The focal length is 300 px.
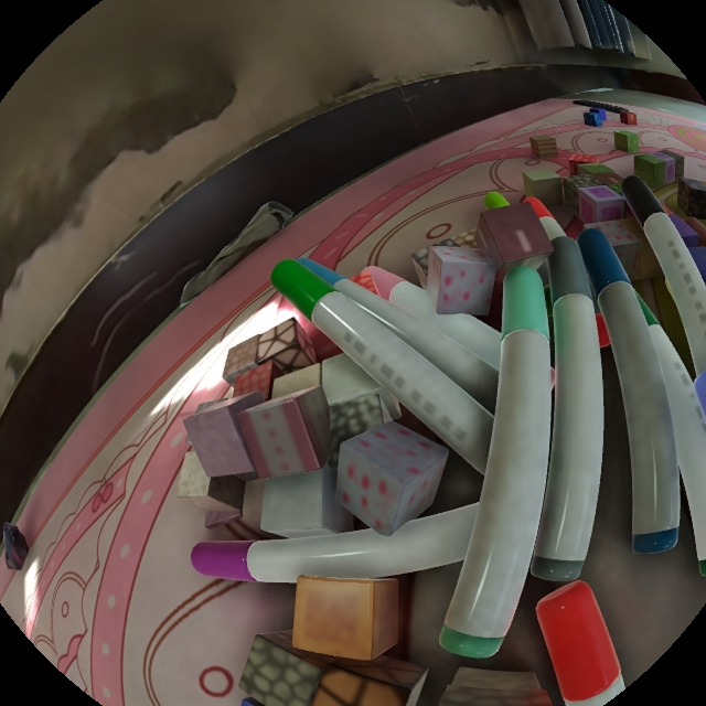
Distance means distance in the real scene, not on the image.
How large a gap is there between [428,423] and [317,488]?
33 millimetres

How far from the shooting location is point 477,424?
0.07m

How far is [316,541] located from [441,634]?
4.2cm

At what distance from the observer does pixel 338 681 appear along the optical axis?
35 millimetres

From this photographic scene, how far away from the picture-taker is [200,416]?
3.01 inches

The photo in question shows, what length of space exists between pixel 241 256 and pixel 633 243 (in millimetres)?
313

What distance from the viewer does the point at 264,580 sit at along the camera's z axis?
0.07m

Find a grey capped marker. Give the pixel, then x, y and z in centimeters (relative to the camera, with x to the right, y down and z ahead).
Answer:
(578, 345), at (5.8, -0.2, 6.2)

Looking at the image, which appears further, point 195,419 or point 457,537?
point 195,419

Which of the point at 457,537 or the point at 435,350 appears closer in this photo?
the point at 457,537

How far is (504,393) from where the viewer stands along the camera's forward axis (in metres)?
0.06

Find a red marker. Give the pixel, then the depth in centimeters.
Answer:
[571,603], 3.3 centimeters

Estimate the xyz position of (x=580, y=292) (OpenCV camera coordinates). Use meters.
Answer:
(0.066, -0.018, 0.068)

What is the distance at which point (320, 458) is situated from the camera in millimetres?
72

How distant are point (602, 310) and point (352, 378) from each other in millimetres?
83

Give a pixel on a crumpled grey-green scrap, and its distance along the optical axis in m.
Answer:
[225, 259], 0.276 m

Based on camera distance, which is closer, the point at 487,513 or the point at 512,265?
the point at 487,513

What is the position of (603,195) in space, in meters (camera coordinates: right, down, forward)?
(0.126, -0.079, 0.097)

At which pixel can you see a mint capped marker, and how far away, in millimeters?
(521, 503), 45 millimeters

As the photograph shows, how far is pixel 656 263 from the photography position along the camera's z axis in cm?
7.5

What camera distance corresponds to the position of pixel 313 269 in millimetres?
115

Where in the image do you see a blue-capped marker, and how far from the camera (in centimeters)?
(645, 392), 4.7 centimeters
